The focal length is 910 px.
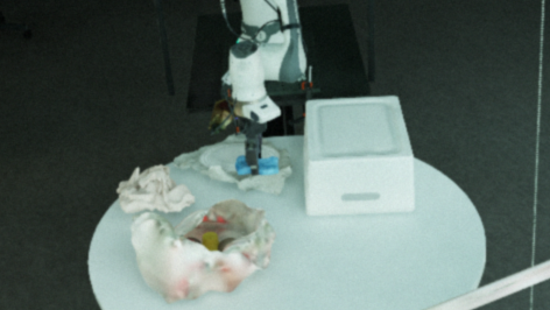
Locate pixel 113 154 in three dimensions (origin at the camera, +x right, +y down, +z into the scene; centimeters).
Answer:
(-76.0, -0.3, 428.7)

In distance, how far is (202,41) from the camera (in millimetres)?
3177

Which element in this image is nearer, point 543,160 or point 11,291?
point 11,291

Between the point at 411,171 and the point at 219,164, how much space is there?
0.55 metres

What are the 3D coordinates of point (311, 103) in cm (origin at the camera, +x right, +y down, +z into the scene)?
(10.5, -14.8, 259.8)

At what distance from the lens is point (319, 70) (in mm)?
2906

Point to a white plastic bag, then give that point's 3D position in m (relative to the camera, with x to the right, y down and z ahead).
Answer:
(161, 241), at (-0.260, 0.199, 2.083)

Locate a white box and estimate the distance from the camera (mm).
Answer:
[378, 171], 2323 mm

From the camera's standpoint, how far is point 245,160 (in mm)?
2451

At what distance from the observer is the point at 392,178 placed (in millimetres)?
2333

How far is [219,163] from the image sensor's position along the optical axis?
8.341ft

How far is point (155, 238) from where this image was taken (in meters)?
2.10

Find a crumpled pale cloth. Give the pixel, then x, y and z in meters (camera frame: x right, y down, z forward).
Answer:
(152, 183), at (-0.331, 0.077, 2.449)

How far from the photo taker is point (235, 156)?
2.58 m

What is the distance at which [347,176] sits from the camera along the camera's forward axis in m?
2.33

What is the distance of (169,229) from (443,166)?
2162 mm

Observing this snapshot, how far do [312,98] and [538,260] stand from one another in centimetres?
122.0

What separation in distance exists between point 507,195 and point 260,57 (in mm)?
1863

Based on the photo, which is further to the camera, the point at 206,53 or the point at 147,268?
the point at 206,53

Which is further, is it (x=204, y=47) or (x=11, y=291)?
(x=11, y=291)
